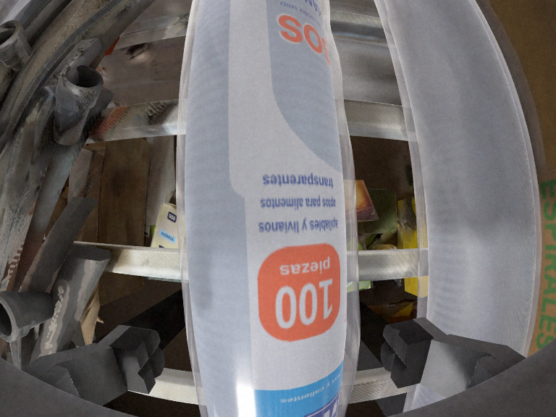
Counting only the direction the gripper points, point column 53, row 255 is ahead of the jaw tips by 0.044 meters.
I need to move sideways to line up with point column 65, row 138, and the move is 0.131 meters left.
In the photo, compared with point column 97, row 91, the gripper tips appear lower.
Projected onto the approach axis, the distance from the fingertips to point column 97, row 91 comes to 0.040 meters.
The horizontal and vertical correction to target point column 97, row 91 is 0.100 meters left and 0.113 meters up.
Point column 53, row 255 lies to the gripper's left.
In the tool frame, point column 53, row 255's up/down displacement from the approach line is 0.016 meters up.
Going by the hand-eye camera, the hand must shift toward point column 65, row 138 up.
